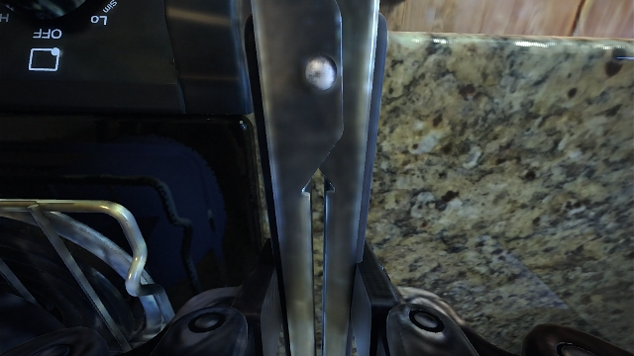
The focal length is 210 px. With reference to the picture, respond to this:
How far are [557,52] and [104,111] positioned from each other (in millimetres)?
231

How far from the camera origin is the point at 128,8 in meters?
0.103

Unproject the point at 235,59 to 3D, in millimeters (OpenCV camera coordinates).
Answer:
(-38, -55, 99)

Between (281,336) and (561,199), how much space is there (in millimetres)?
255

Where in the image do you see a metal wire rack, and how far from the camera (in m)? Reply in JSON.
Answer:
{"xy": [103, 207], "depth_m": 0.110}

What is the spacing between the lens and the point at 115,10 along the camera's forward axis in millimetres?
103

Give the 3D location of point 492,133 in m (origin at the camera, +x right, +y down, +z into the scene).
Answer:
(0.104, -0.027, 0.127)

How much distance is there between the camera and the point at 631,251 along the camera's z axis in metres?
0.165

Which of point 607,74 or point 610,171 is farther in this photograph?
point 610,171

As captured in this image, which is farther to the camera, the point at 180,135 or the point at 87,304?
the point at 87,304

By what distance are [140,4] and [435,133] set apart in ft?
0.551

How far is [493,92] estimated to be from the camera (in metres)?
0.117

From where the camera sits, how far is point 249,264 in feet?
0.496

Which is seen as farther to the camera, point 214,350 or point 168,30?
point 168,30

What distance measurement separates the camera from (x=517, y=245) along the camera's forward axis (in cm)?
16.2

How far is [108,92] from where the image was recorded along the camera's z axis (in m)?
0.101

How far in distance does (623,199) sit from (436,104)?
0.155 m

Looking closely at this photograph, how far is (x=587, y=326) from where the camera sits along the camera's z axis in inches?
8.01
